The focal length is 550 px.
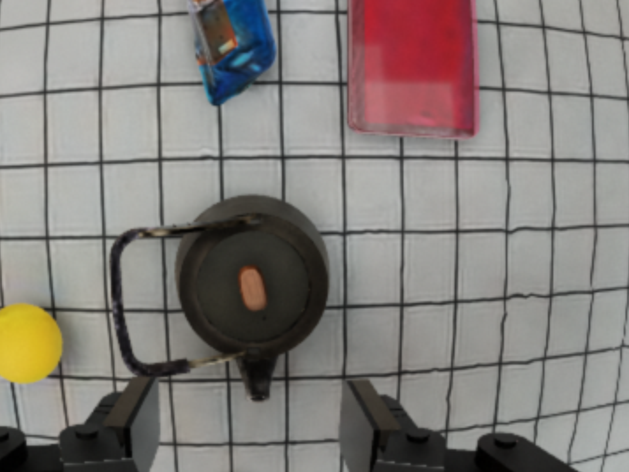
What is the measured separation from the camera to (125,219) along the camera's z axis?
1.070 ft

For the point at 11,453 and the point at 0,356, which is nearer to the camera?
the point at 11,453

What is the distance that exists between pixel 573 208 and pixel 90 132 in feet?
1.097

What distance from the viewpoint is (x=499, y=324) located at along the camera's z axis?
0.365 m

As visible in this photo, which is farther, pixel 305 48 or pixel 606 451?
pixel 606 451

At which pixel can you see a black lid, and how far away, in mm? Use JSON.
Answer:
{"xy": [244, 279], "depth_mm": 276}

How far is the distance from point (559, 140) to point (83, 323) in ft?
1.144

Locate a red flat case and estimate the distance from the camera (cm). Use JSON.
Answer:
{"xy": [432, 78], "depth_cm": 32.7}

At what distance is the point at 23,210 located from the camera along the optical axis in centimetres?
31.6

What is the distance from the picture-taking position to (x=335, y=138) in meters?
0.337

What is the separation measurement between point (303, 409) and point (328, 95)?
0.673 feet

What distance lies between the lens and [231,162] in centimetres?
33.1

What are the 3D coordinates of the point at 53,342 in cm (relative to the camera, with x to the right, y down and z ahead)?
(-15.4, 6.5, 29.5)

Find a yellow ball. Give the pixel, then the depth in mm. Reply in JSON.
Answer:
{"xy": [36, 344], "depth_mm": 283}

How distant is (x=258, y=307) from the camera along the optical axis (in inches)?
10.96

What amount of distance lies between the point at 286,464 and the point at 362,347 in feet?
0.320

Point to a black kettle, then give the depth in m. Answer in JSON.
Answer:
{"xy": [256, 208], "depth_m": 0.291}

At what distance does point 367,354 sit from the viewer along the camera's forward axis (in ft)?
1.162

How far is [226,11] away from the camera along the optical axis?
28.2cm

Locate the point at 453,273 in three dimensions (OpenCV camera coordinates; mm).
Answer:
(93, 25, 357)

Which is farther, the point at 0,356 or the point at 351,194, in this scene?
the point at 351,194
